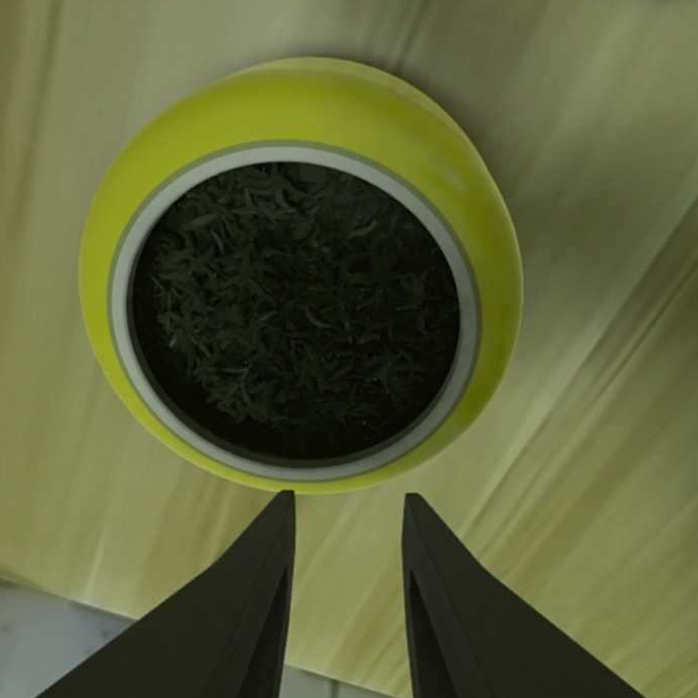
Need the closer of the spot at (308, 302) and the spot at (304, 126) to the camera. the spot at (304, 126)
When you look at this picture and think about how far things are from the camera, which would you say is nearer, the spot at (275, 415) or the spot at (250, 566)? the spot at (250, 566)
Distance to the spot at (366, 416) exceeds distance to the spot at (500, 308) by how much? approximately 0.04 metres
